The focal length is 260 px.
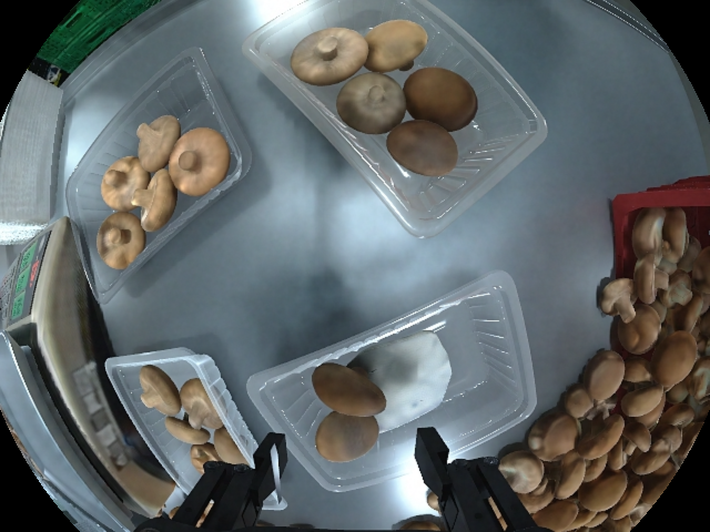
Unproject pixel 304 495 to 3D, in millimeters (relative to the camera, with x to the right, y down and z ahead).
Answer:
(-52, 239, 197)

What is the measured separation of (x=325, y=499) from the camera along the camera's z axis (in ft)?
0.648

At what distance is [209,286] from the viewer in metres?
0.170

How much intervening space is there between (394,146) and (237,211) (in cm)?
10.9

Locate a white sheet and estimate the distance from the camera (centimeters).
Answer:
[402, 376], 16.5 centimeters

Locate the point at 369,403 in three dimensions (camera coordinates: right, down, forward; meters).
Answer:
(0.009, 0.079, 0.136)

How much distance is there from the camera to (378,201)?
0.163 metres

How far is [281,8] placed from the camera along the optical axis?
14.2 cm

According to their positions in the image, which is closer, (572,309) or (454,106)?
(454,106)

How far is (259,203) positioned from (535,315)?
0.726 ft

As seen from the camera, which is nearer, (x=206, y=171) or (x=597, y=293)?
(x=206, y=171)

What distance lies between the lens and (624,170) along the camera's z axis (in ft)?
0.509

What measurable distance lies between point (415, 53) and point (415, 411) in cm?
23.8

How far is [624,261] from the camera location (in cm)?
15.4

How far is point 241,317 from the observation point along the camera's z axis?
17.3 cm

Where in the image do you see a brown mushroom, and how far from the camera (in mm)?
(344, 389), 135 mm

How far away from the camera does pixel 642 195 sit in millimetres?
116

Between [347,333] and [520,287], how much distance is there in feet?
0.432

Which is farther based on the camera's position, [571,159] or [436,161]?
[571,159]
